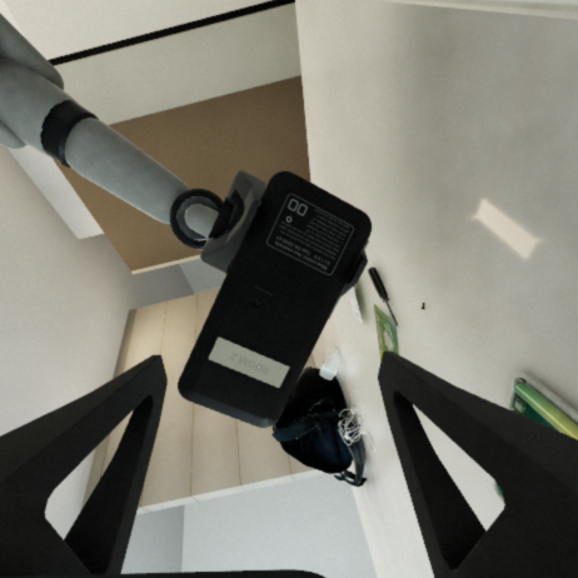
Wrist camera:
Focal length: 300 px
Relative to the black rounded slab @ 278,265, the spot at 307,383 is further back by 90.5 cm.
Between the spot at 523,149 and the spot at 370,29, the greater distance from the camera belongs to the spot at 370,29.
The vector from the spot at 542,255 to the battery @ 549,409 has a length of 8.4 cm.
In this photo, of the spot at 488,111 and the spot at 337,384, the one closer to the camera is the spot at 488,111.
